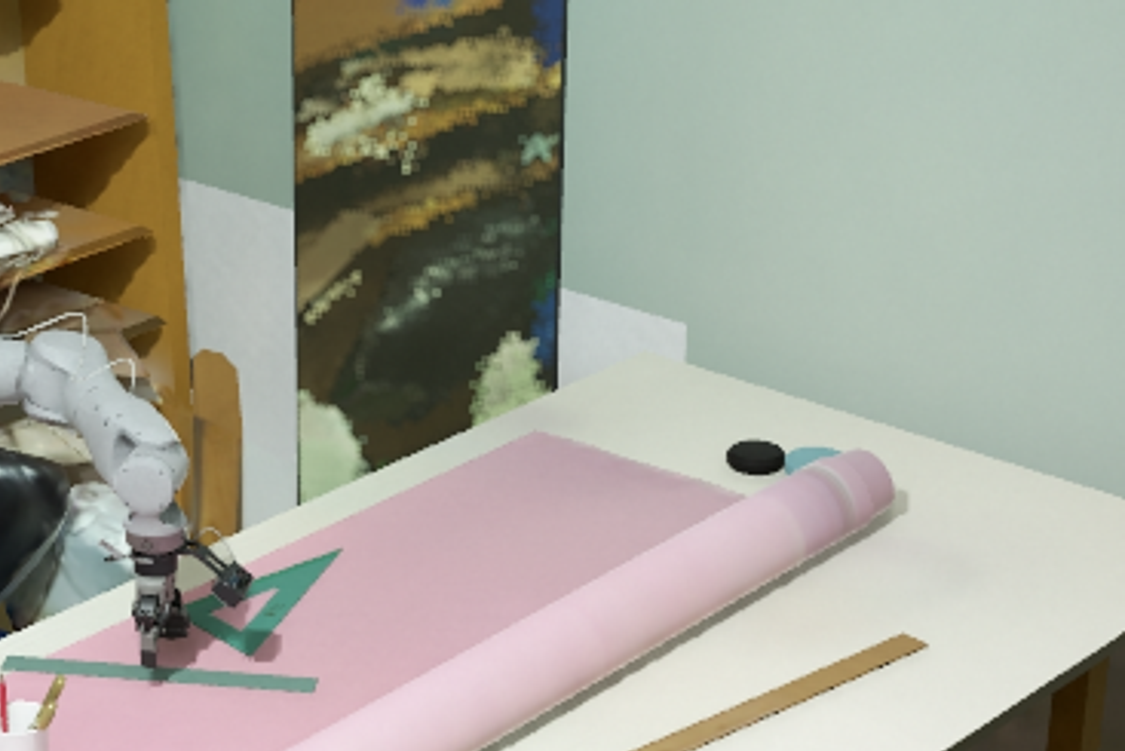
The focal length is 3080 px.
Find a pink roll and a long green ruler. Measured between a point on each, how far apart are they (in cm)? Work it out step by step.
Pink roll: at (452, 556), depth: about 433.5 cm
Long green ruler: at (118, 666), depth: about 403.0 cm
Offset in the image plane: about 47.2 cm
Depth offset = 433.5 - 403.0 = 30.5 cm
Total distance = sqrt(offset in the image plane^2 + depth offset^2) = sqrt(47.2^2 + 30.5^2) = 56.2 cm
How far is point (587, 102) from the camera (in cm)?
497.2
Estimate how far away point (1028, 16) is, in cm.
438.2
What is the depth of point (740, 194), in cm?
482.7
